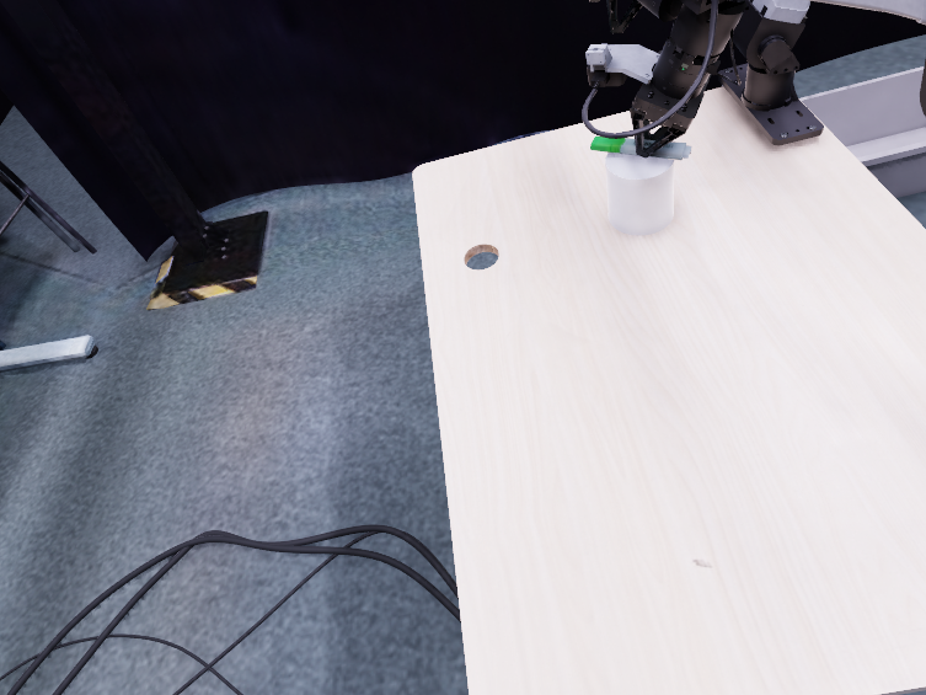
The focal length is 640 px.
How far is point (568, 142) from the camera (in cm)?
101.2
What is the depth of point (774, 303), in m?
0.72
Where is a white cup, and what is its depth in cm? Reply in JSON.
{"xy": [653, 197], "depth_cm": 79.4}
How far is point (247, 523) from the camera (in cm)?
136.2
